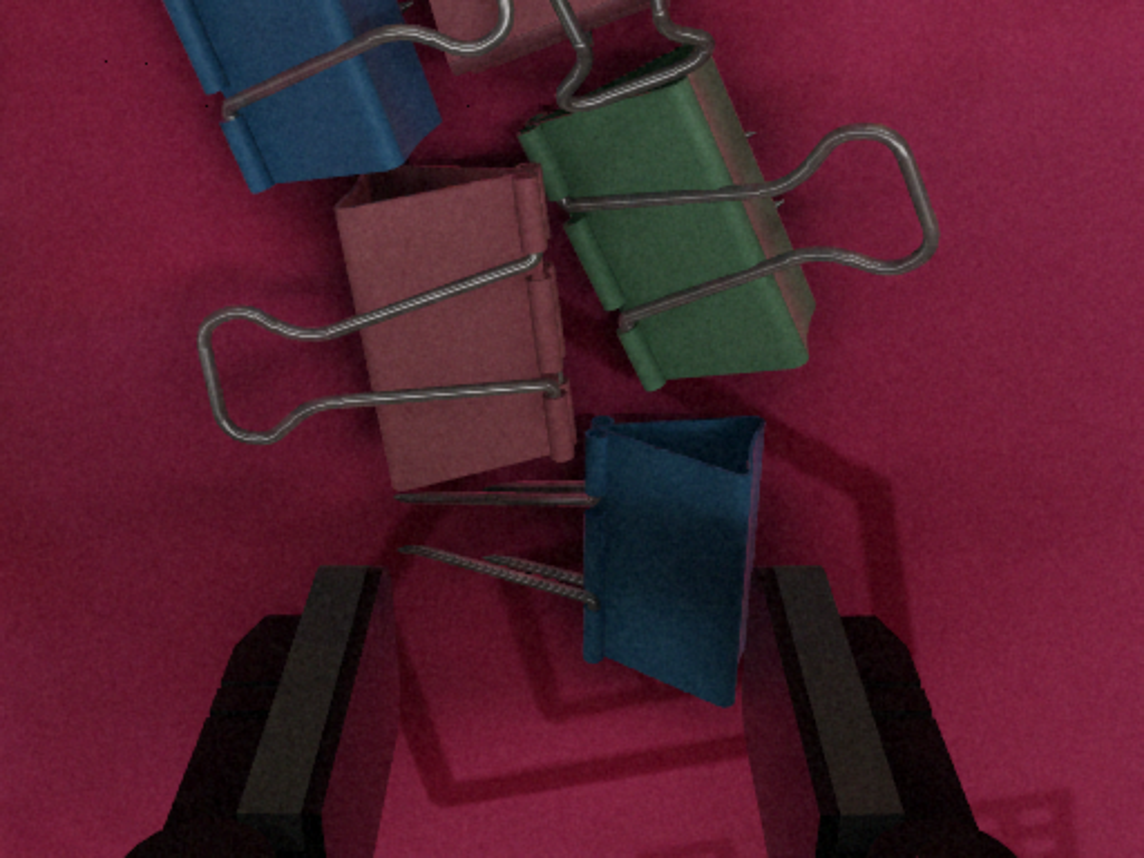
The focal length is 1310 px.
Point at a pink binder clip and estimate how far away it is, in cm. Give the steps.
Pixel: (463, 275)
Endpoints: (198, 354), (560, 307)
Apparent size = sqrt((560 - 198)**2 + (354 - 307)**2) = 365 px
Real size ~ 3.7 cm
Distance = focal length * real size / apparent size = 1310 * 3.7 / 365 = 13.3 cm
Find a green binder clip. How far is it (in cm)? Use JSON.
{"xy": [637, 175], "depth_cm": 12.9}
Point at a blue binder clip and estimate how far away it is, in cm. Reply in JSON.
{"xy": [675, 481], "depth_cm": 14.5}
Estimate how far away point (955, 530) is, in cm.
16.0
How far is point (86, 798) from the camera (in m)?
0.182
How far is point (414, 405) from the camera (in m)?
0.136
